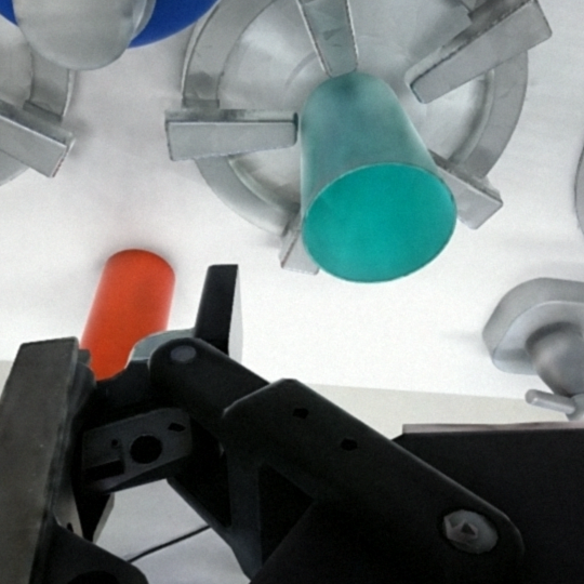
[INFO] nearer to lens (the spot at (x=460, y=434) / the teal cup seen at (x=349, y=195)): The spot at (x=460, y=434).
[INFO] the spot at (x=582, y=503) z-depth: 8.4 cm.
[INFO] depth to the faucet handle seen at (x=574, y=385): 31.9 cm.
